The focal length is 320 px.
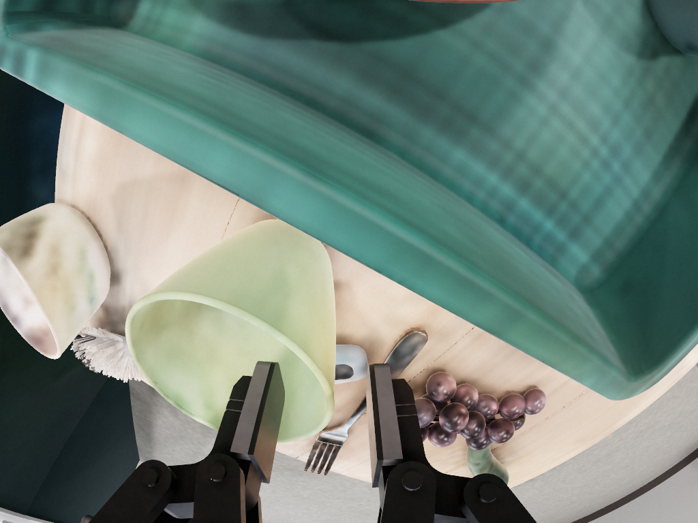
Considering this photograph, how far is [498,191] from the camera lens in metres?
0.130

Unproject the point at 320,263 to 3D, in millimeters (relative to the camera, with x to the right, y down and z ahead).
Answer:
(-12, 1, 132)

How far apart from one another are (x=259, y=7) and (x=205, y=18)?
2.6cm

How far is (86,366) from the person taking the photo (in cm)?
20.8

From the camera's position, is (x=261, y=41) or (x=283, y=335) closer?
(x=283, y=335)

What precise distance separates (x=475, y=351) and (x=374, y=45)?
17.9 cm

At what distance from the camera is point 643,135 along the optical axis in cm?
10.1

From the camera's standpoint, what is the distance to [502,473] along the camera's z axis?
247 mm

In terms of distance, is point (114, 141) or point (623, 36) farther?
point (114, 141)

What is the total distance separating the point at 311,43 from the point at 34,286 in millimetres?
187

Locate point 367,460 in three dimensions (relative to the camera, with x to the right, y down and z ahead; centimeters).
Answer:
(1.9, 20.7, 28.2)

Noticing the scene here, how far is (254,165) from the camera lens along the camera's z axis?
6.4 centimetres

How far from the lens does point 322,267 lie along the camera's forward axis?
0.428 ft

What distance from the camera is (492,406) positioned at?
0.192 metres

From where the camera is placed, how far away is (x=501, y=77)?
0.342ft

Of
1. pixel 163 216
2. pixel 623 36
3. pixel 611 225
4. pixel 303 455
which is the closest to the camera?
pixel 623 36

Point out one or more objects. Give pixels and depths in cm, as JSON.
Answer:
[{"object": "thin utensil", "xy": [325, 438], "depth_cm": 25.4}, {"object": "white cup", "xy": [65, 275], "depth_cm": 13.3}, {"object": "dark purple grapes", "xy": [472, 419], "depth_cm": 18.2}]

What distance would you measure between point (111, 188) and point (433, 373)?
24.3 cm
